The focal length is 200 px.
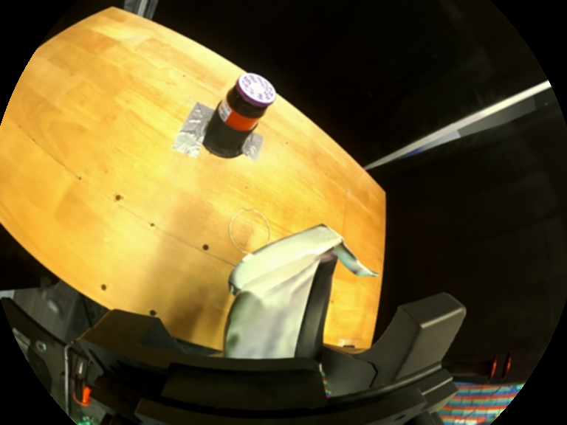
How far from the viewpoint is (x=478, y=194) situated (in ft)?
1.457

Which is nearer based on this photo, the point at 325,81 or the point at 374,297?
the point at 374,297

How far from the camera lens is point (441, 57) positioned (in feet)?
1.303

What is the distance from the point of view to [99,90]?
0.223 metres

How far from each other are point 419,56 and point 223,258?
82.6 cm

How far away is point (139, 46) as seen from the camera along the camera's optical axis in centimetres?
28.1

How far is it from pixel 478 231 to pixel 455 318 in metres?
0.656

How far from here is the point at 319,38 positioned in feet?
1.768

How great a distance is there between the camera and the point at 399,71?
51.8cm

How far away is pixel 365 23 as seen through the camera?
422 mm

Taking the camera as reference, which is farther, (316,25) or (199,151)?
(316,25)

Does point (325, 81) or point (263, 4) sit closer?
point (263, 4)

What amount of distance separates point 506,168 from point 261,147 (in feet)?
2.612

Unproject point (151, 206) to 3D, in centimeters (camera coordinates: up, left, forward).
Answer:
(0.8, 19.8, 26.2)

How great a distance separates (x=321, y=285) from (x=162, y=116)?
0.375 m

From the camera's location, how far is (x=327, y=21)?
1.338ft

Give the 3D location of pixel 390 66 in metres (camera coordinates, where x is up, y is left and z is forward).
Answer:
(0.509, -0.373, 0.517)

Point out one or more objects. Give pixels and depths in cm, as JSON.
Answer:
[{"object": "white headset", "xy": [279, 327], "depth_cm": 8.7}, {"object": "jar", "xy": [230, 106], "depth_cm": 27.0}]
